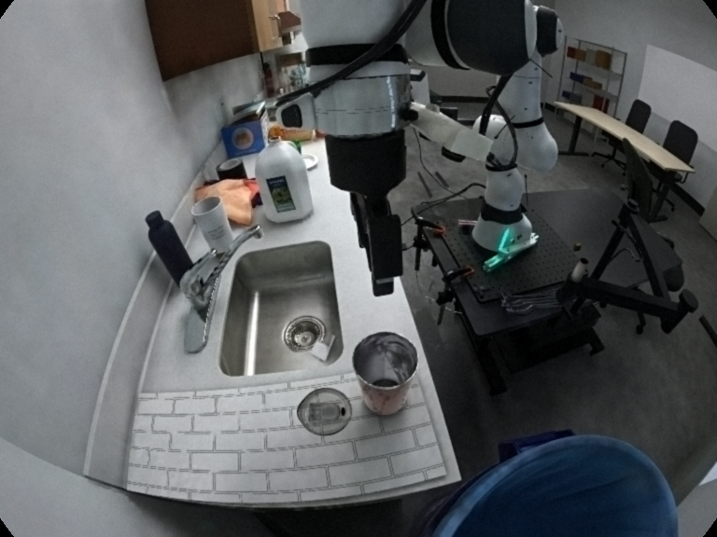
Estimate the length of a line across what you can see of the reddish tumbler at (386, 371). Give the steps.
Physical size ≈ 8.6 cm
Opposite edges: (358, 381), (419, 361)
Size in the image = sqrt((419 - 358)^2 + (381 - 361)^2) = 64 px
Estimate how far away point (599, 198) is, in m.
1.144
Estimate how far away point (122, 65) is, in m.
0.489
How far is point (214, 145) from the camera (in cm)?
120.4
